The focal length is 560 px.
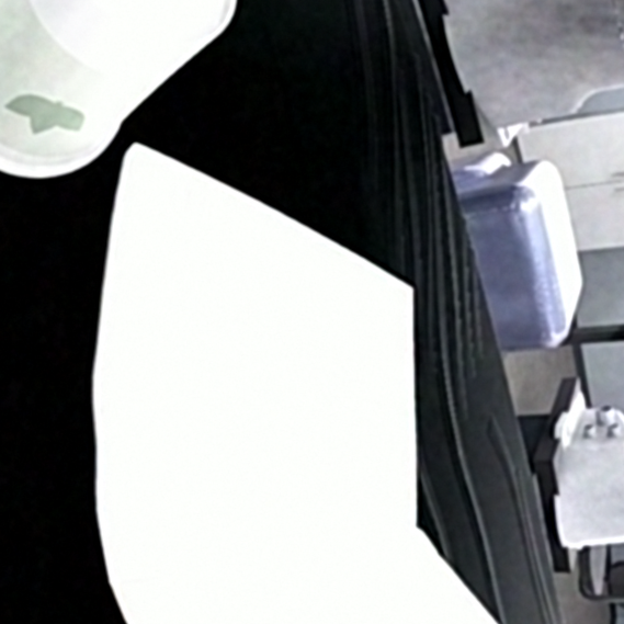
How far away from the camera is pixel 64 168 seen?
0.557ft

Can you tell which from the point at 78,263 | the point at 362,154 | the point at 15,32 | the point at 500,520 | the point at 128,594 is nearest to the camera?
the point at 15,32

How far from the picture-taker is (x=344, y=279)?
0.29m

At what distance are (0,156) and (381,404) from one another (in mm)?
225

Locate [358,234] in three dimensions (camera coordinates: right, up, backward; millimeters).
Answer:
(25, 44, -316)

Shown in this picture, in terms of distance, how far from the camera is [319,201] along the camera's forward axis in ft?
0.95

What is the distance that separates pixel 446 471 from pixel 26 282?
0.30m

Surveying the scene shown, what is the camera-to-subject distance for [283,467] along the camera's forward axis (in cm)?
23.0

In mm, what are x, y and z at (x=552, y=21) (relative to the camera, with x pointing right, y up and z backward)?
(177, 253, -401)

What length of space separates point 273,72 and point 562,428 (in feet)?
1.62

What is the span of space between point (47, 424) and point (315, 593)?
0.417 ft

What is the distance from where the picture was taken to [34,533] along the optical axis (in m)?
0.14

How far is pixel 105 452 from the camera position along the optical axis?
0.17 metres

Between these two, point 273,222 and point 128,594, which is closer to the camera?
point 128,594

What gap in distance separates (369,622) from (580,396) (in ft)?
1.90

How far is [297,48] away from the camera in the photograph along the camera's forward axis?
291mm

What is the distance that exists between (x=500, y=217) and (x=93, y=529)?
0.53m

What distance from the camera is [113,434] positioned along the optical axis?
0.553 ft

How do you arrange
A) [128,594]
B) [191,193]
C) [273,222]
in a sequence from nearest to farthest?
[128,594]
[191,193]
[273,222]

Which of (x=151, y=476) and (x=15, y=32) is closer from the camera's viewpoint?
(x=15, y=32)

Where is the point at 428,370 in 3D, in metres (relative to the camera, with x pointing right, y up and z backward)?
(0.076, -0.038, -0.363)

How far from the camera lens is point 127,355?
0.18 m
